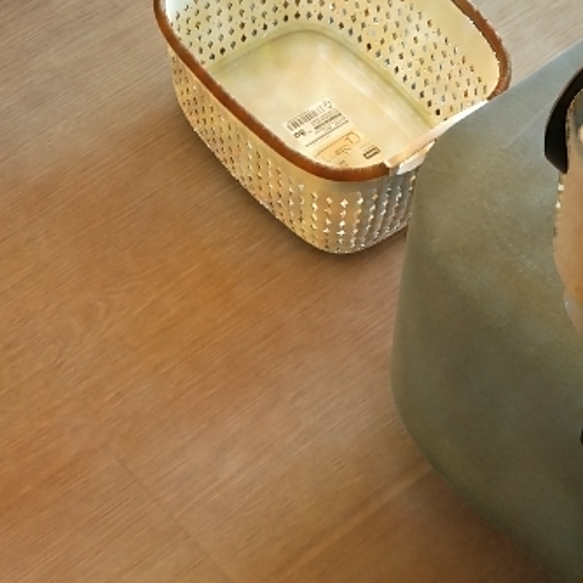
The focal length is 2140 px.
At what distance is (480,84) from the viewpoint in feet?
6.141

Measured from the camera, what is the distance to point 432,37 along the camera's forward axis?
1913mm

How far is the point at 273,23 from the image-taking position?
80.04 inches

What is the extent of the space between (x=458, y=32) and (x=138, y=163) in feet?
1.018

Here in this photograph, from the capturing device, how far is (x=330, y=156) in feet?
6.338

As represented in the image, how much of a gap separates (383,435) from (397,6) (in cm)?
40.7

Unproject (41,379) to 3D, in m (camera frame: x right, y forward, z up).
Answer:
(-0.210, 1.802, -0.074)

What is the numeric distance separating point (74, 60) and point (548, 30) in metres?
0.451

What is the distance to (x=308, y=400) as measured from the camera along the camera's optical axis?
5.902ft

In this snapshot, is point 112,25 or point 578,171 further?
point 112,25

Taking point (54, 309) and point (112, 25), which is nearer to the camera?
point (54, 309)

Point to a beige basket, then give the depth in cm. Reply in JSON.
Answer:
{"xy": [339, 189], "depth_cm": 177.3}

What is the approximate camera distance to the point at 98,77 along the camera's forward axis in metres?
1.988

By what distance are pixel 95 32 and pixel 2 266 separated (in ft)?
0.911

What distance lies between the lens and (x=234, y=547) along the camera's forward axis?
1.719 metres

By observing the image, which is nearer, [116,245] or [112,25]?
[116,245]

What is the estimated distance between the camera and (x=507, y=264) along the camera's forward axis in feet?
4.850

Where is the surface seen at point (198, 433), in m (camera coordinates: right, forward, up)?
(-0.077, 1.777, -0.118)
